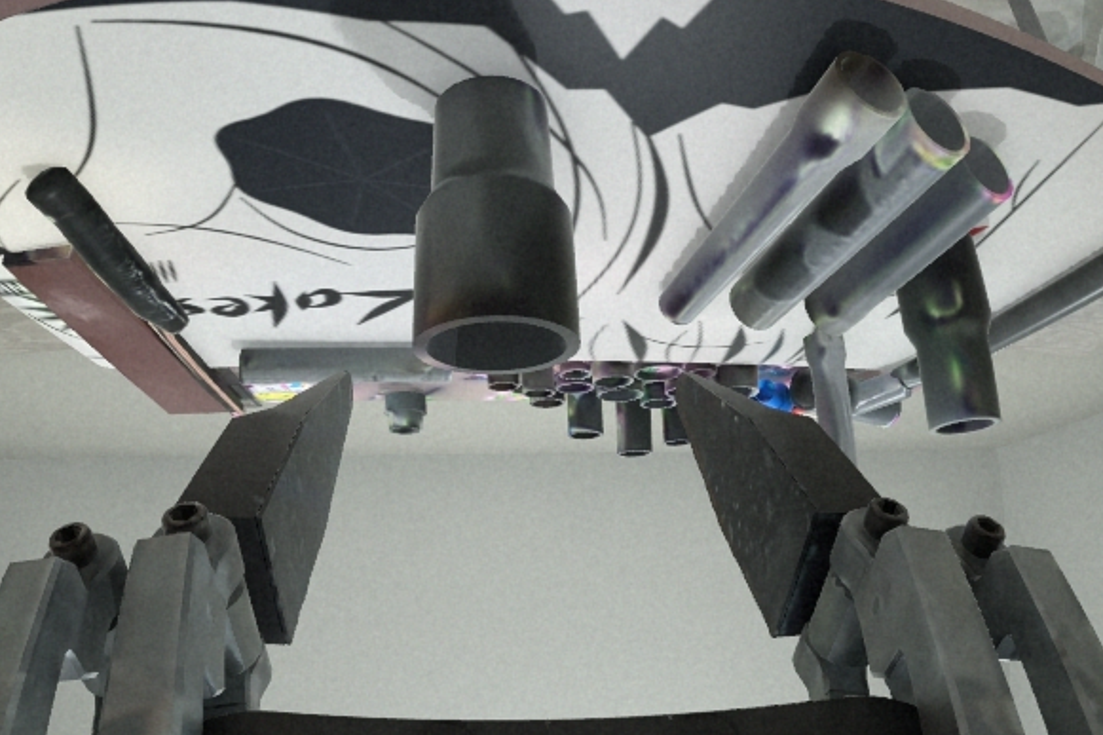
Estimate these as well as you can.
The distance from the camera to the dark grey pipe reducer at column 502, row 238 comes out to 6.0 in.
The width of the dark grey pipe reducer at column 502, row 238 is 1.6 in.
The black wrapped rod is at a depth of 7.8 in.
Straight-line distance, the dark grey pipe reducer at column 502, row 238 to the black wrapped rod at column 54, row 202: 6.5 in.
